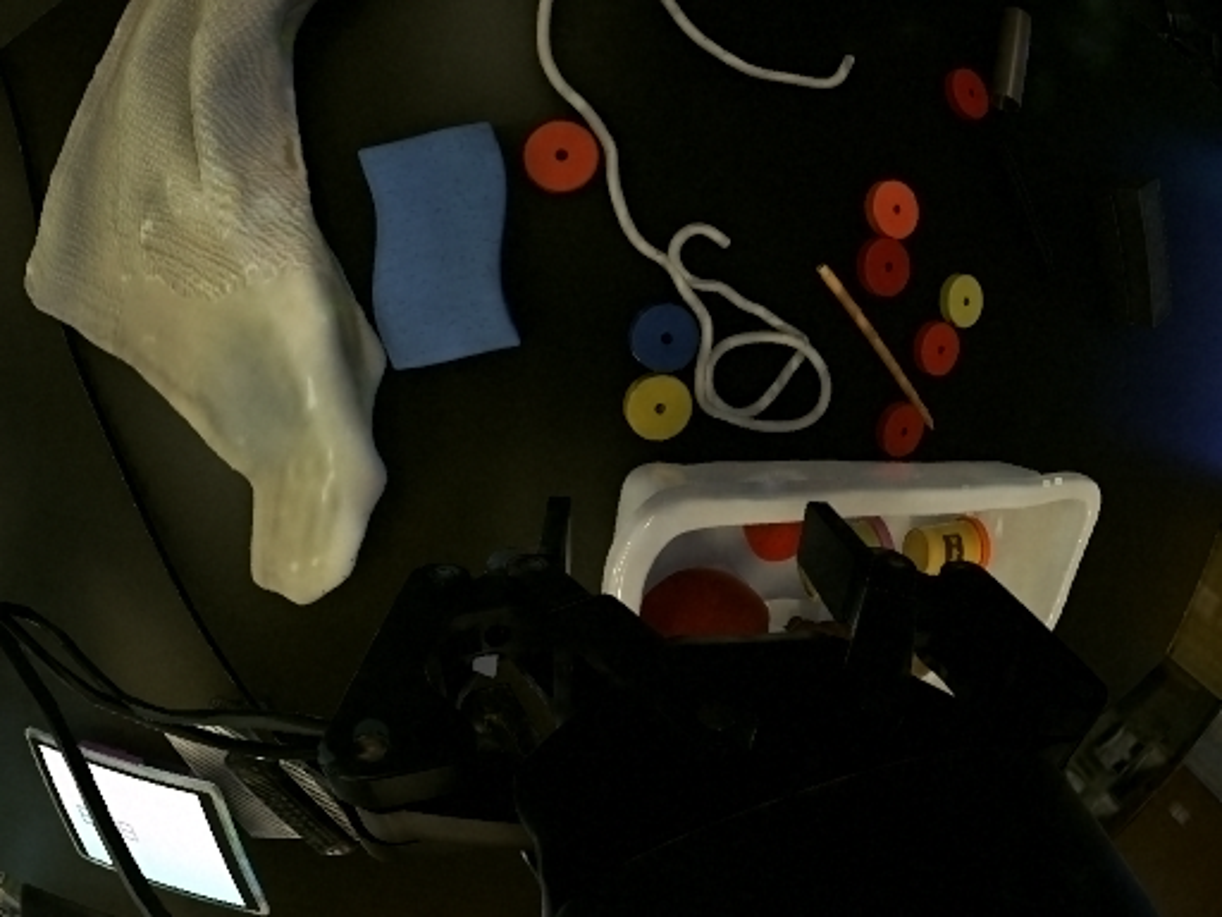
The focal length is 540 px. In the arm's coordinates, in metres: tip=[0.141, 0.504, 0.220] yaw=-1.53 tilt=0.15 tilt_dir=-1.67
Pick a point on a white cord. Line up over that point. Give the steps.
White cord: pixel (741, 416)
Spot straight below the gripper: (611, 405)
Error right in the picture ~ 0.070 m
Error up in the picture ~ -0.003 m
Picture right, in the arm's axes = (cos(yaw), sin(yaw)) = (cos(-1.53), sin(-1.53)) = (0.041, -0.999)
Picture up, in the arm's axes = (-sin(yaw), cos(yaw)) = (0.999, 0.041)
Move = error right * picture right + error up * picture up = 0.070 * (0.041, -0.999) + (-0.003) * (0.999, 0.041) = (0.000, -0.070) m
New position = tip + move = (0.141, 0.504) + (0.000, -0.070) = (0.141, 0.434) m
Distance to move = sqrt(0.000**2 + (-0.070)**2) = 0.070 m
Lined up already (within 0.02 m)? 0.070 >= 0.02, so no
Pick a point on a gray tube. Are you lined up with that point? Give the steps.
Gray tube: pixel (1008, 41)
Spot straight below the gripper: (611, 405)
Error right in the picture ~ 0.270 m
Error up in the picture ~ 0.284 m
Picture right, in the arm's axes = (cos(yaw), sin(yaw)) = (cos(-1.53), sin(-1.53)) = (0.041, -0.999)
Picture up, in the arm's axes = (-sin(yaw), cos(yaw)) = (0.999, 0.041)
Move = error right * picture right + error up * picture up = 0.270 * (0.041, -0.999) + 0.284 * (0.999, 0.041) = (0.295, -0.258) m
New position = tip + move = (0.141, 0.504) + (0.295, -0.258) = (0.436, 0.246) m
Distance to move = sqrt(0.295**2 + (-0.258)**2) = 0.392 m
Lined up (within 0.02 m)? 0.392 >= 0.02, so no
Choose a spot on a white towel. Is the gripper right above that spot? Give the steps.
White towel: pixel (206, 118)
Spot straight below the gripper: (611, 405)
Error right in the picture ~ -0.196 m
Error up in the picture ~ 0.153 m
Picture right, in the arm's axes = (cos(yaw), sin(yaw)) = (cos(-1.53), sin(-1.53)) = (0.041, -0.999)
Picture up, in the arm's axes = (-sin(yaw), cos(yaw)) = (0.999, 0.041)
Move = error right * picture right + error up * picture up = -0.196 * (0.041, -0.999) + 0.153 * (0.999, 0.041) = (0.145, 0.202) m
New position = tip + move = (0.141, 0.504) + (0.145, 0.202) = (0.286, 0.706) m
Distance to move = sqrt(0.145**2 + 0.202**2) = 0.249 m
Lined up (within 0.02 m)? 0.249 >= 0.02, so no
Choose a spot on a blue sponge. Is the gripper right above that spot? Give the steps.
Blue sponge: pixel (440, 302)
Spot straight below the gripper: (611, 405)
Error right in the picture ~ -0.089 m
Error up in the picture ~ 0.058 m
Picture right, in the arm's axes = (cos(yaw), sin(yaw)) = (cos(-1.53), sin(-1.53)) = (0.041, -0.999)
Picture up, in the arm's axes = (-sin(yaw), cos(yaw)) = (0.999, 0.041)
Move = error right * picture right + error up * picture up = -0.089 * (0.041, -0.999) + 0.058 * (0.999, 0.041) = (0.054, 0.091) m
New position = tip + move = (0.141, 0.504) + (0.054, 0.091) = (0.195, 0.595) m
Distance to move = sqrt(0.054**2 + 0.091**2) = 0.106 m
Lined up (within 0.02 m)? 0.106 >= 0.02, so no
